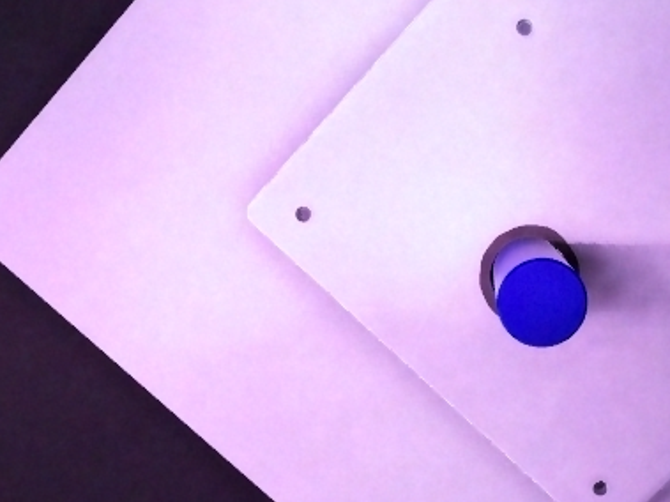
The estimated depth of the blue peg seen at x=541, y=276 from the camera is 0.16 m.
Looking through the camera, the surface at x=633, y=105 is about 0.19 m away.
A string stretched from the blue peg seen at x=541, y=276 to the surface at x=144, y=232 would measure 0.10 m.
